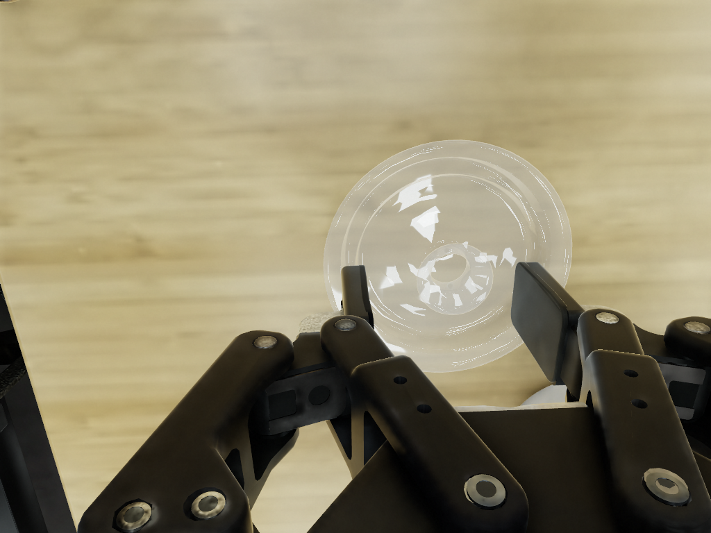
From the camera's viewpoint, the closer of the spot at column 325, row 370 and the spot at column 181, row 201 is the spot at column 325, row 370.
The photo places the spot at column 571, row 83 at a depth of 18.3 centimetres.
The camera is separated from the spot at column 300, row 157 by 19.0 centimetres.
The spot at column 344, row 12 appears at a camera distance of 17.2 centimetres.
From the viewpoint of this photo, the spot at column 320, row 171 is 19.2 centimetres away.
